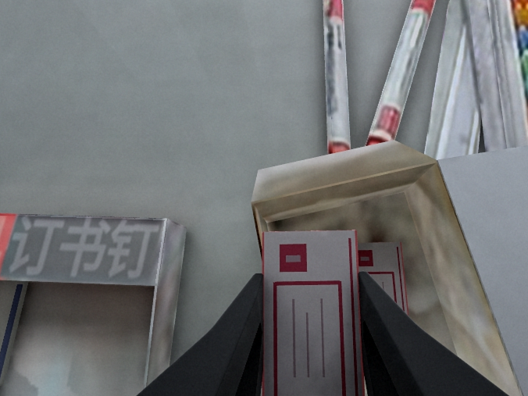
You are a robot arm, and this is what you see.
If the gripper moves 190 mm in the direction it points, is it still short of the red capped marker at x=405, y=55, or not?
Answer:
no
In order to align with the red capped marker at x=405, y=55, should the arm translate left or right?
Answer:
The answer is right.
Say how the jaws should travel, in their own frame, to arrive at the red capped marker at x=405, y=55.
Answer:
Move 64 mm right, 52 mm up and 144 mm forward.
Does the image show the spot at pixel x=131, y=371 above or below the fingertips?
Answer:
The spot at pixel x=131, y=371 appears below the fingertips in the image.
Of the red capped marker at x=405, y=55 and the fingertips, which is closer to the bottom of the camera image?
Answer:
The fingertips are closer to the bottom edge than the red capped marker at x=405, y=55.
